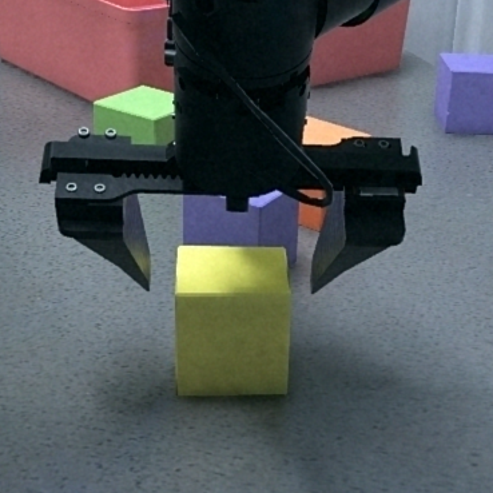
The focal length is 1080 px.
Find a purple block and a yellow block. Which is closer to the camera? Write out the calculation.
Purple block: pixel (476, 82), depth ≈ 94.0 cm
Yellow block: pixel (237, 337), depth ≈ 54.1 cm
Compare the depths: 54.1 < 94.0
Closer: yellow block
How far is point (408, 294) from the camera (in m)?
0.68
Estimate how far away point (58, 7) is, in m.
0.93
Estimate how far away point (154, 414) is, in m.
0.54
